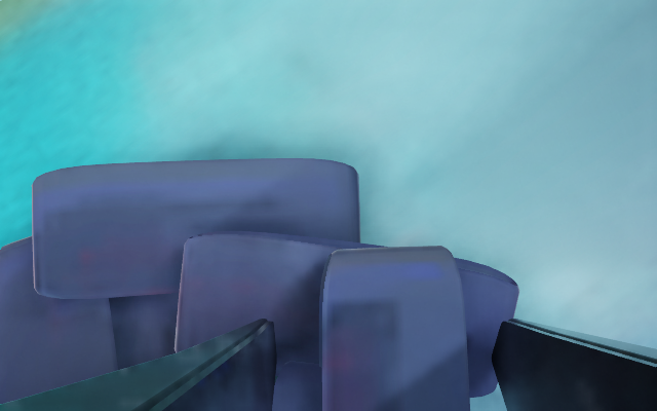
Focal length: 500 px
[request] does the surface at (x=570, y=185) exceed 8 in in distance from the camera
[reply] No.
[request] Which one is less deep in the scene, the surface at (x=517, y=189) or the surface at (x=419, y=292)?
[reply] surface at (x=419, y=292)
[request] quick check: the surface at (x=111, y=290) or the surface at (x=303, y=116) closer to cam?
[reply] surface at (x=111, y=290)
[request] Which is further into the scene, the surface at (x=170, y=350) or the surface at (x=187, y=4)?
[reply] surface at (x=187, y=4)
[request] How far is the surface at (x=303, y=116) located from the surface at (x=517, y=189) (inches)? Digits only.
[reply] 2.1
